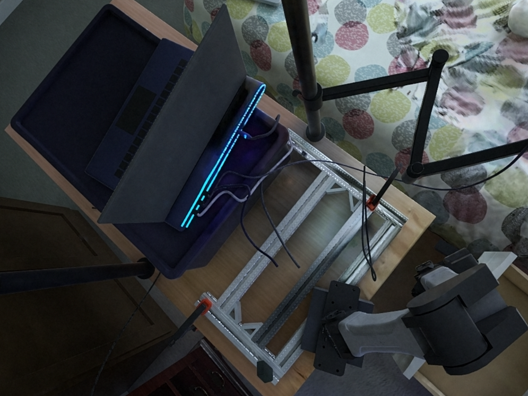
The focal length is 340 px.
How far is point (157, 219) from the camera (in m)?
0.66
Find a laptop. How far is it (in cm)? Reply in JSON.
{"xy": [157, 131], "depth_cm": 47.9}
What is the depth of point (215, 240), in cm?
78.7
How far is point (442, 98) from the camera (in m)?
1.12
